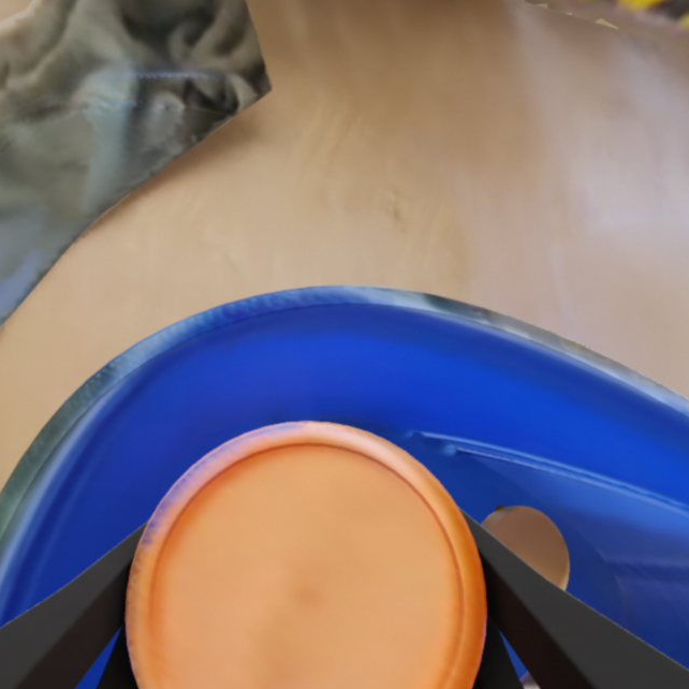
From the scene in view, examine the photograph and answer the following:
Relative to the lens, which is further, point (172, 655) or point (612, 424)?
point (612, 424)

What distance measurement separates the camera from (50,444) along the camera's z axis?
0.101 metres

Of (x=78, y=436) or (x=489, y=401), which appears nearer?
(x=78, y=436)

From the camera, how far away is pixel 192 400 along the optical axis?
137mm

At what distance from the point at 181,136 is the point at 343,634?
261 mm

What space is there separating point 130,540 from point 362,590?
0.045 metres

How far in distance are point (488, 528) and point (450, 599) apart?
0.120 metres

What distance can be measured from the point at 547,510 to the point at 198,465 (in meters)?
0.175

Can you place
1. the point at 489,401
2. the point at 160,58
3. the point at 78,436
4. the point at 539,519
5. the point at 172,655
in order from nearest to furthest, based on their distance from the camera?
1. the point at 172,655
2. the point at 78,436
3. the point at 489,401
4. the point at 539,519
5. the point at 160,58

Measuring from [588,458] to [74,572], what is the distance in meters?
0.165

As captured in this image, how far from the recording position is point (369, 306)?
12.1cm

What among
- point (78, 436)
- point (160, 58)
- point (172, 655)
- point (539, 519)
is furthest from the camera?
point (160, 58)

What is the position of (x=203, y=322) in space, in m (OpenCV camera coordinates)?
(-0.037, -0.005, 0.115)

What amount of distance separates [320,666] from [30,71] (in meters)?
0.331

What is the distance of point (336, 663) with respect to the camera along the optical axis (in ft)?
0.223

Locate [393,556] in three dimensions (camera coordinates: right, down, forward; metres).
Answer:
(0.008, 0.037, 0.075)

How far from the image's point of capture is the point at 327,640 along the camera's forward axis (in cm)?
6.9

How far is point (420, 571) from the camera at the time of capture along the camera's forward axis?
0.242 ft

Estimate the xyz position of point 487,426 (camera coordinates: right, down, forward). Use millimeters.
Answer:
(55, 32, 170)

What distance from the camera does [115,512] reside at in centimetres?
13.2

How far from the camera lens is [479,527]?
3.47 inches

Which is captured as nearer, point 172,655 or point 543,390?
point 172,655

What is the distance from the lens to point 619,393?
0.392 ft
